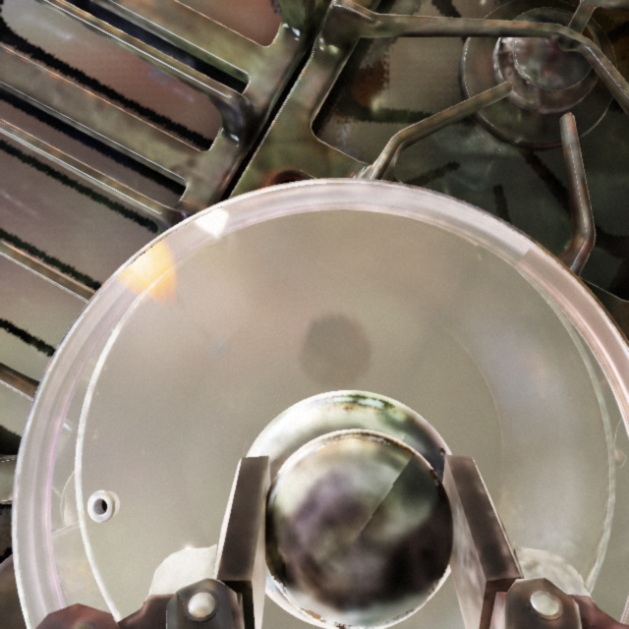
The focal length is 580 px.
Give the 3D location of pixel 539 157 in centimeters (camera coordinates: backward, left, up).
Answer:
(-32.7, -12.6, 8.8)

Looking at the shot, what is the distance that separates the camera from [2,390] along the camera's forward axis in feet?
1.04

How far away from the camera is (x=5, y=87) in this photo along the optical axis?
0.31 meters

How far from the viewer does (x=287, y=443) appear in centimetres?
15.1

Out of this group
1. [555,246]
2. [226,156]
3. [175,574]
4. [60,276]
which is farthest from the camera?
[555,246]

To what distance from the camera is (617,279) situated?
32.0cm

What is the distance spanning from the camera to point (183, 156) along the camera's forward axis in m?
0.30

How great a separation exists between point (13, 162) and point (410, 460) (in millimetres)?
301

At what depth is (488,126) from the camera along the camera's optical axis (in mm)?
324

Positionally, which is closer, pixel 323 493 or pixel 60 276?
pixel 323 493

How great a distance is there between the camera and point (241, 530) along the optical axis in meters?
0.11

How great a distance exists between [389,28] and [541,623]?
265mm

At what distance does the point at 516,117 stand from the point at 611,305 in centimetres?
11.5

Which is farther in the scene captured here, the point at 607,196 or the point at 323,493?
the point at 607,196

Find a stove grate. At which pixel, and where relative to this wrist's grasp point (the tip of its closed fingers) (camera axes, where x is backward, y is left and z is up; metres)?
[206, 33], offset (-0.163, 0.066, 0.189)

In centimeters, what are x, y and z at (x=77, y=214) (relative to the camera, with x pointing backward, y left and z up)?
(-32.5, 13.3, 5.6)

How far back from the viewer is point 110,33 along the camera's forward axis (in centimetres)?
27.6

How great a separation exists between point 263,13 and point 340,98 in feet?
0.22
